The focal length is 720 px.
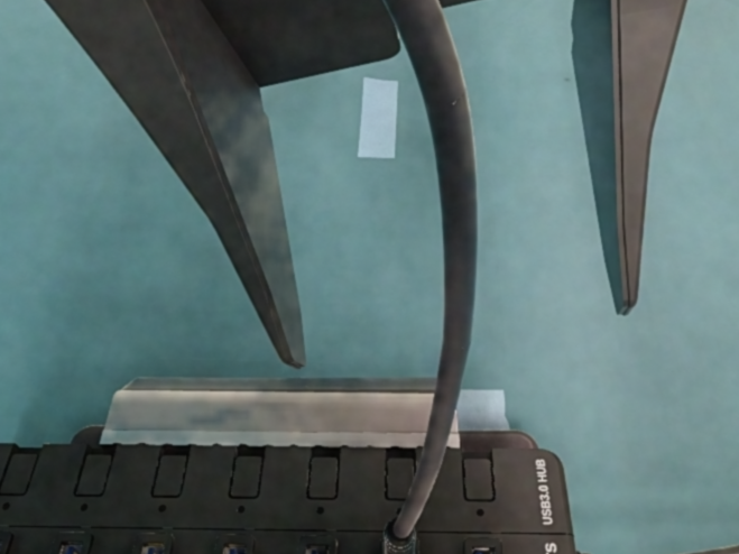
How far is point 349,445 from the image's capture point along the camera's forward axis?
19.9 centimetres

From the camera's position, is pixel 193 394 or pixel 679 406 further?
pixel 679 406

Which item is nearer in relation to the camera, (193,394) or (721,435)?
(193,394)

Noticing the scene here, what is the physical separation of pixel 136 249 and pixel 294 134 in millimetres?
98

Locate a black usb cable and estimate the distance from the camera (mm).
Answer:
[459,187], 67 mm

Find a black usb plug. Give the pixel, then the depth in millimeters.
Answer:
(396, 548), 153 millimeters

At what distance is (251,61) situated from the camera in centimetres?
18.8

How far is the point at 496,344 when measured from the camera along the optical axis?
28.3 centimetres

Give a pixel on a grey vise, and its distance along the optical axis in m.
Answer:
[260, 411], 0.206 m

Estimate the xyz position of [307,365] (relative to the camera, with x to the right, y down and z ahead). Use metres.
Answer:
(-0.024, 0.034, 0.279)

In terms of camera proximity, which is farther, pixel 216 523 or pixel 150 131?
pixel 216 523

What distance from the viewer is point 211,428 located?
0.203 meters

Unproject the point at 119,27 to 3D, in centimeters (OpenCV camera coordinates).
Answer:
(-4.5, -4.5, 13.2)

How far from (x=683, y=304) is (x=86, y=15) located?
24.9 cm

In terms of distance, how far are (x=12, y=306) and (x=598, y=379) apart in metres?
0.237

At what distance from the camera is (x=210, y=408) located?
0.207 meters

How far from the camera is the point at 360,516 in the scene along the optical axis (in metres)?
0.186

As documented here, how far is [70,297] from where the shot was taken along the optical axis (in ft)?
0.989

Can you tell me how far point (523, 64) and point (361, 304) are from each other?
179 millimetres

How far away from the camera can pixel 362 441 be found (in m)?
0.200
